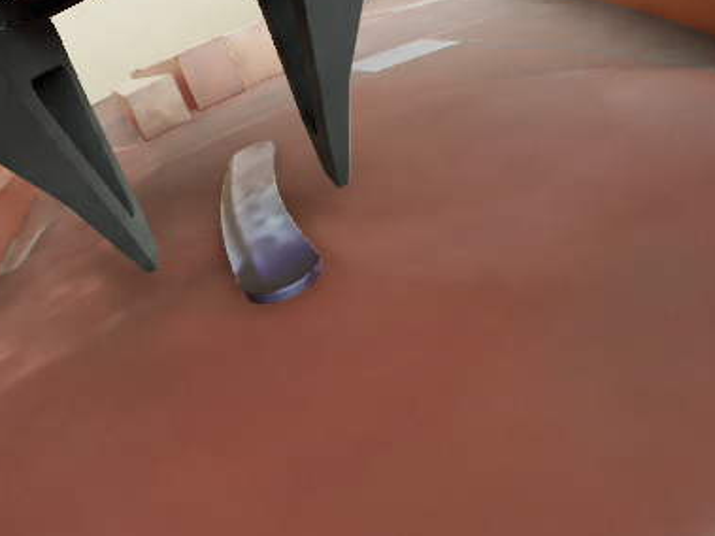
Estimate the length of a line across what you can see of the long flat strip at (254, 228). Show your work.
Real span ≈ 2.1 cm
Edge pixels: (224, 241), (288, 214)
Apparent span = √((288 − 224)² + (241 − 214)²) = 69 px
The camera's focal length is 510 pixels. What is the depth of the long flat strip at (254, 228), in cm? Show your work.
Depth = focal length × real span / apparent span = 510 × 2.1 / 69 = 15.5 cm
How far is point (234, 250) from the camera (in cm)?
14.1
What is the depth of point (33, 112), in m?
0.087
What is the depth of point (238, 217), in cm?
16.1
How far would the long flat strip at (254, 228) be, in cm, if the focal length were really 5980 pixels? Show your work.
Depth = focal length × real span / apparent span = 5980 × 2.1 / 69 = 182.0 cm
